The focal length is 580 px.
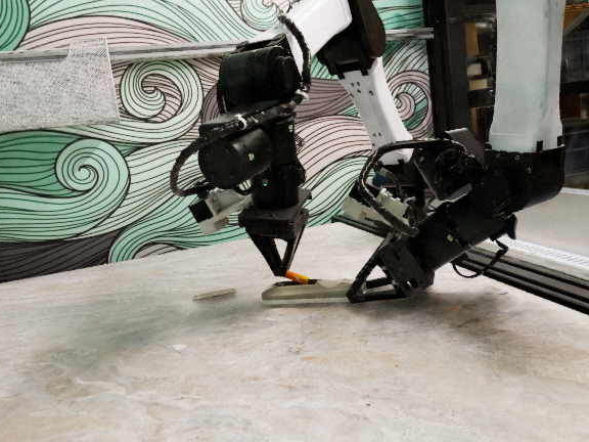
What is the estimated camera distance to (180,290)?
87.7cm

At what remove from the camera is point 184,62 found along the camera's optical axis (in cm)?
121.7

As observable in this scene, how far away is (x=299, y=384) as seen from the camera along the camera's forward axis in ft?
1.672

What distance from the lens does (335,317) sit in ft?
2.182

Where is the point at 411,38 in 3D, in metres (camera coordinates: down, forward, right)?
(-0.418, 1.311, 0.268)

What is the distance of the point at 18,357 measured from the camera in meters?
0.677

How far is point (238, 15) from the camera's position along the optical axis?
1236 millimetres

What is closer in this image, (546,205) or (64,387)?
(64,387)

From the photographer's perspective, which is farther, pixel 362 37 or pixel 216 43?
pixel 216 43

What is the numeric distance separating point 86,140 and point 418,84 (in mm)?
761

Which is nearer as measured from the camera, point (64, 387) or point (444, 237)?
point (64, 387)

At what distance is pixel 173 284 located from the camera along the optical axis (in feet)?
2.996

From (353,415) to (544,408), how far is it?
14.1 centimetres

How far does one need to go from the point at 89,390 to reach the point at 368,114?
1.899 ft

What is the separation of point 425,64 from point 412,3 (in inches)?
5.65

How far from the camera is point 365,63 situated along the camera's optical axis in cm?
83.7

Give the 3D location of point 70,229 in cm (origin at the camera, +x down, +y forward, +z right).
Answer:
(1.8, 119.1, -45.8)
